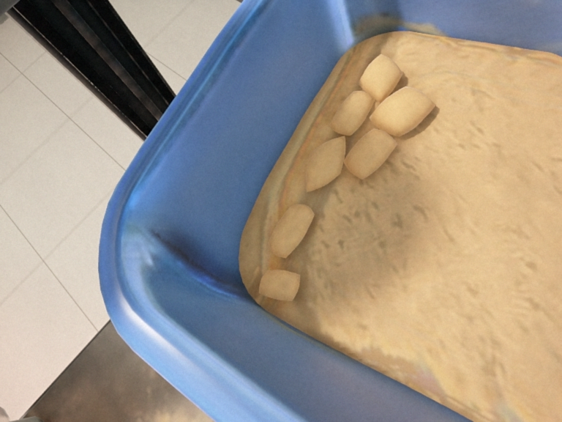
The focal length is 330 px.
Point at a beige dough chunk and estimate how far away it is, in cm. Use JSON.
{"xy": [347, 120], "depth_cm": 21.9}
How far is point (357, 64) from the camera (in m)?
0.241
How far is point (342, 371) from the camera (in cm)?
16.8
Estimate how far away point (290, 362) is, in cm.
14.9
